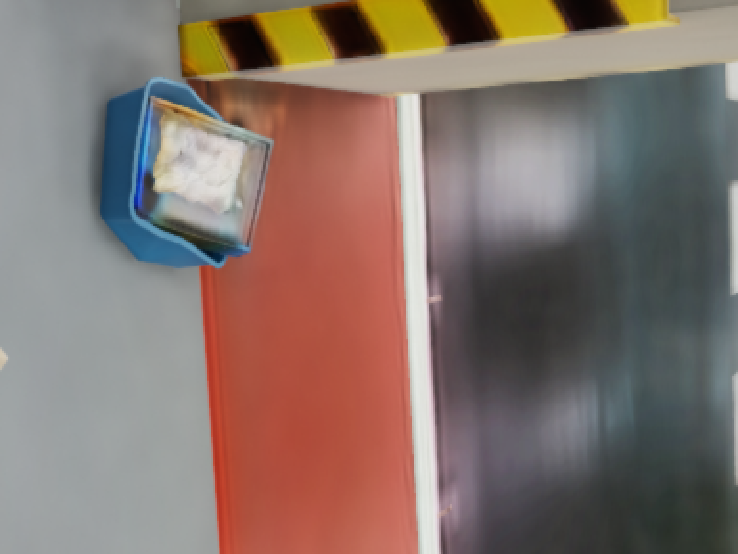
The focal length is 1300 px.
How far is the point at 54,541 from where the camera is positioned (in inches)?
72.00

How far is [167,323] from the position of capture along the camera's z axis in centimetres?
209.5

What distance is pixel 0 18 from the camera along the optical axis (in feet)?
5.809

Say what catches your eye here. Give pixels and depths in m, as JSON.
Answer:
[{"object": "rectangular container", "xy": [206, 232], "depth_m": 2.039}, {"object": "blue bin", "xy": [115, 142], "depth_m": 1.934}]

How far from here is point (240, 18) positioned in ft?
6.851

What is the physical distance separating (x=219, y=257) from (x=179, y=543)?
1.550 ft

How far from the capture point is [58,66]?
1.874 metres

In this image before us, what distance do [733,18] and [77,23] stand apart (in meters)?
0.948

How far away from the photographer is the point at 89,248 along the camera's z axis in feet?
6.305

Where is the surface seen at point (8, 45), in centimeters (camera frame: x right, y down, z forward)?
(-49.2, -31.6, 178.2)

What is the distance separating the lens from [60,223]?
1865mm

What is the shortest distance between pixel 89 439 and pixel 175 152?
454 millimetres

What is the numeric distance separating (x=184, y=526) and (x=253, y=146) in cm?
63.1

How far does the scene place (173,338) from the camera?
2.108 meters

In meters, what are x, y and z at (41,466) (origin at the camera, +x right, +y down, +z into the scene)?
(-0.462, 0.267, 1.809)
